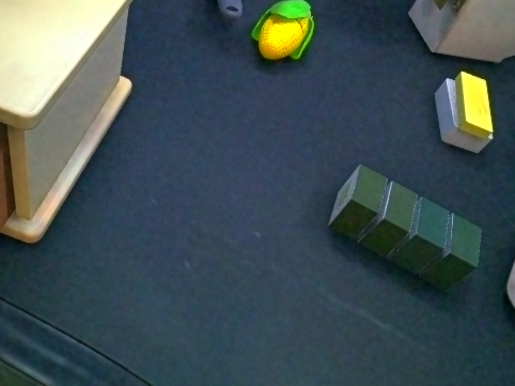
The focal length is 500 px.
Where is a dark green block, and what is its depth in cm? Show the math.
Location: (457, 265)
Endpoints: (438, 287), (472, 223)
Size in the image = sqrt((472 - 438)^2 + (287 - 223)^2) = 72 px
Real size ≈ 4.9 cm
Depth = focal length * real size / size in the image = 500 * 4.9 / 72 = 34.0 cm
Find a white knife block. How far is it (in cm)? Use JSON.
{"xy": [502, 33], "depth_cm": 53.1}
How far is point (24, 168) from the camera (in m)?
0.252
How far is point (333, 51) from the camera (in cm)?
50.5
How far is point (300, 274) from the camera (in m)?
0.325
